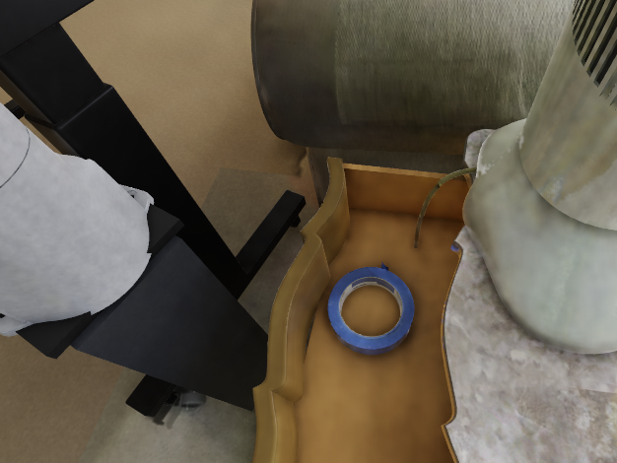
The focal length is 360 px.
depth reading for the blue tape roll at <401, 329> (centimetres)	40.9
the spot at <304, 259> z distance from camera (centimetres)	40.4
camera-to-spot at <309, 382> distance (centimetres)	42.0
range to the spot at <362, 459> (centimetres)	36.6
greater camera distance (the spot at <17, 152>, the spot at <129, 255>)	spot at <129, 255>
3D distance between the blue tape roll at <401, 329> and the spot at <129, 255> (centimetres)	30.0
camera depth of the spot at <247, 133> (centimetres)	133.6
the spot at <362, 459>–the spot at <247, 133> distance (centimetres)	116.0
